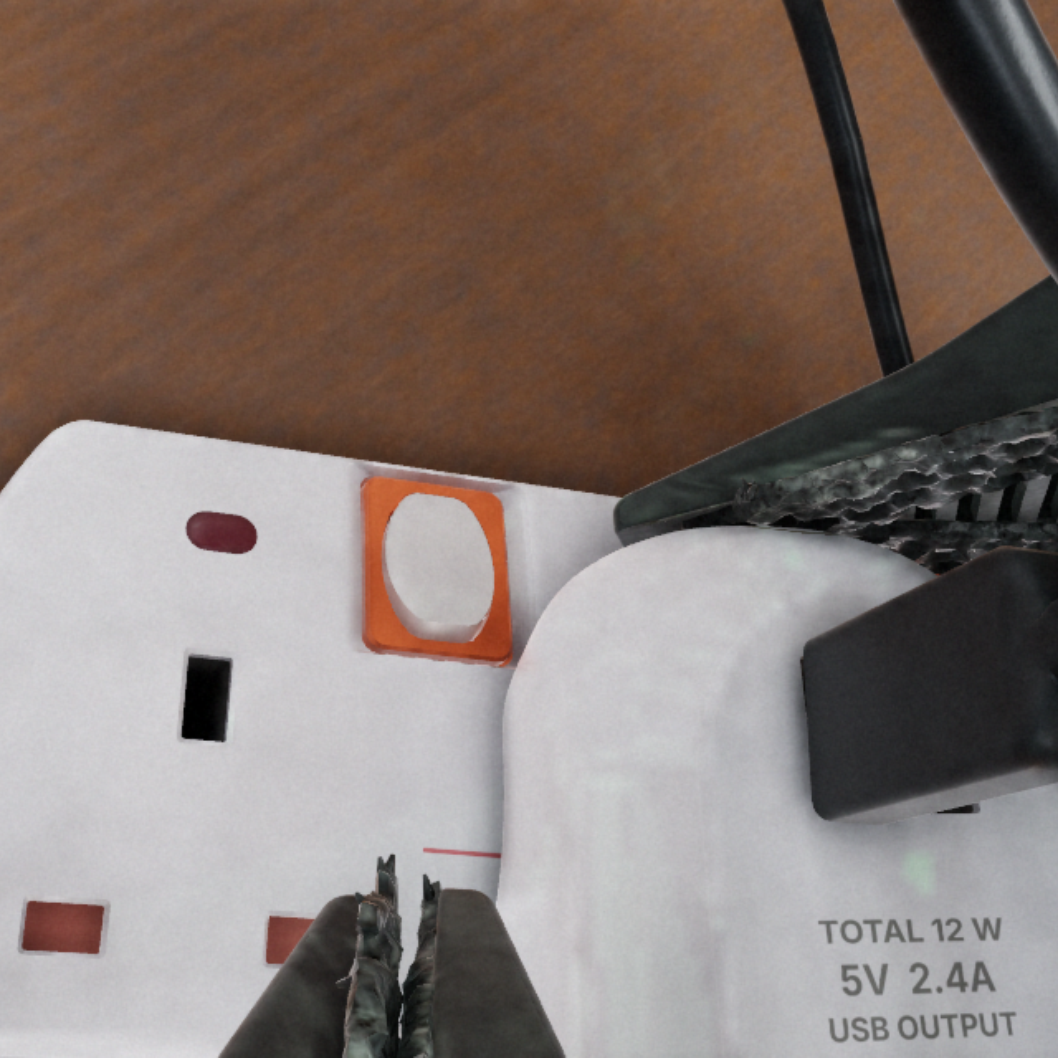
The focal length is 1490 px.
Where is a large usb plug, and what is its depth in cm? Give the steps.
Position in the image: (1032, 701)
Edge pixels: (971, 560), (1026, 790)
Apparent size = sqrt((1026 - 971)^2 + (790 - 560)^2) = 236 px
Actual size: about 1.6 cm
Distance from the camera = focal length * actual size / apparent size = 1490 * 1.6 / 236 = 10.1 cm
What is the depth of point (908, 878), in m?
0.122
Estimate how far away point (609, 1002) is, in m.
0.120
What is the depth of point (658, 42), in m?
0.222
